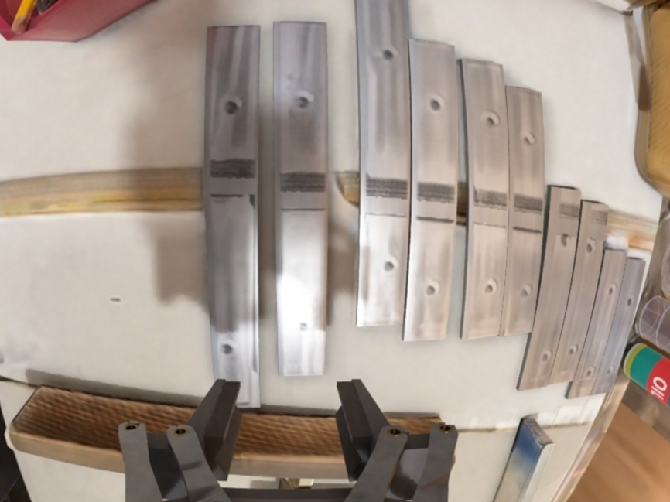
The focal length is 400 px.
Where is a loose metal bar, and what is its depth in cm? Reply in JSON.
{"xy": [235, 55], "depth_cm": 20.8}
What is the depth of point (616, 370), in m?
0.29
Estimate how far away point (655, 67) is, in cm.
20.3
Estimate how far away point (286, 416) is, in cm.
28.3
